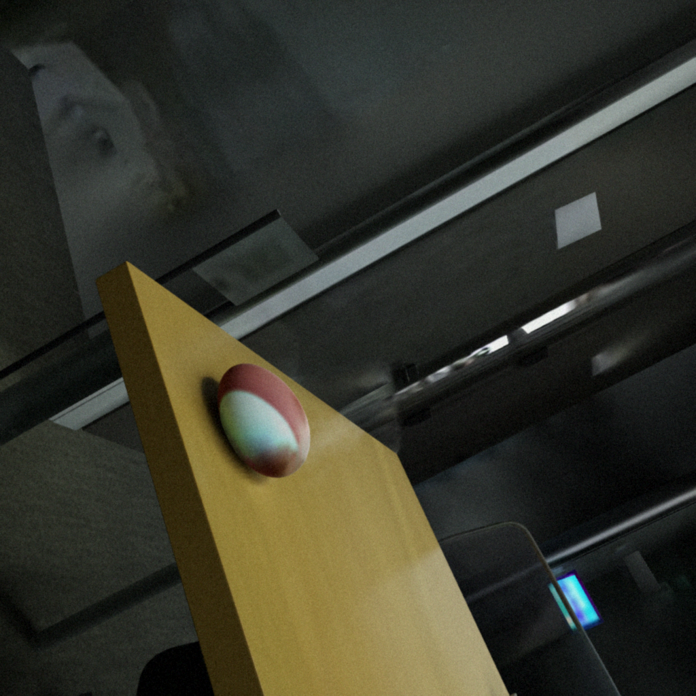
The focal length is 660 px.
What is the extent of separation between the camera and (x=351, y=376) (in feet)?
7.606

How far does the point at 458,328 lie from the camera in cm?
232.8

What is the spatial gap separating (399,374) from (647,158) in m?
1.052

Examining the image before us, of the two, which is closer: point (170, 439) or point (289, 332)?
point (170, 439)

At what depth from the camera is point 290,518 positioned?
1.942 feet

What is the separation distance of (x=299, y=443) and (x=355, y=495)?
13.05 inches

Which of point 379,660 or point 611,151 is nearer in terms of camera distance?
point 379,660

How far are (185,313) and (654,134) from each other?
164.8 cm

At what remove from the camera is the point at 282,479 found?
0.625 metres

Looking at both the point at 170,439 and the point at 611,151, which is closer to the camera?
the point at 170,439

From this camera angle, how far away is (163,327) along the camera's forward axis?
0.542 m

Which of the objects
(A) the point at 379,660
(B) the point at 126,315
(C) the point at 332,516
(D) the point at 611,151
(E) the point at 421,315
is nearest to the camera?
(B) the point at 126,315

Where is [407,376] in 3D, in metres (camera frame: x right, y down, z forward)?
(0.210, 0.100, 2.338)

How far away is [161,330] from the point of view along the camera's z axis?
0.535 m

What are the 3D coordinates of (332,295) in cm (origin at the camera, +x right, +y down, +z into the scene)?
(-4.3, -14.8, 186.1)

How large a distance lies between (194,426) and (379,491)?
0.561 m

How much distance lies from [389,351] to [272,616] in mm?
1834

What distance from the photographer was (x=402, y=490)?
1200 mm

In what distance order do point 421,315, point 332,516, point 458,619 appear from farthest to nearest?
point 421,315 > point 458,619 > point 332,516

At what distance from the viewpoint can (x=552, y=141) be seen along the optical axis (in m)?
1.648

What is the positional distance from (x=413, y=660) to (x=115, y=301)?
0.498 meters

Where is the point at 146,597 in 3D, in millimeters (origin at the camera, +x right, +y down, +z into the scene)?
(-412, 511, 1351)

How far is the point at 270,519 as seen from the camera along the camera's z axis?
1.796 feet
